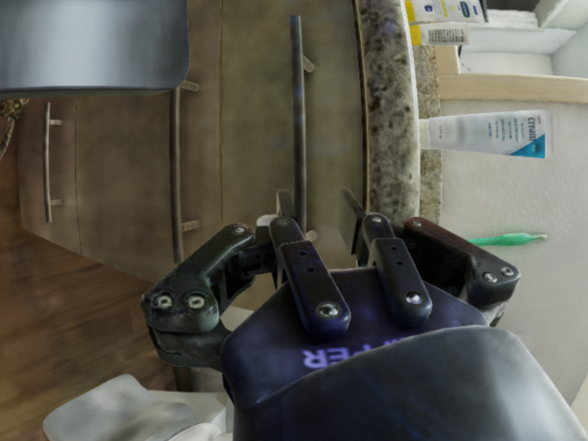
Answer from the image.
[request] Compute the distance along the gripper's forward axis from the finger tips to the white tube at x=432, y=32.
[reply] ~29.5 cm.
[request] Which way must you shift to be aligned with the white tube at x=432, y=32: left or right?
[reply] Right.
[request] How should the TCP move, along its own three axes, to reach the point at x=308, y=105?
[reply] Right 1.0 cm, up 4.5 cm, forward 9.4 cm.
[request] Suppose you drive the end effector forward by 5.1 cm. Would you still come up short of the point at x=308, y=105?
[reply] Yes.
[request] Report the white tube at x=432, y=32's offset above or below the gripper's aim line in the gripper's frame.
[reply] Up 15.4 cm.
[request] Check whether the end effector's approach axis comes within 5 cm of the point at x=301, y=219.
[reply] Yes.
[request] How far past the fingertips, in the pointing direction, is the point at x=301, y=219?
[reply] ~3.4 cm.
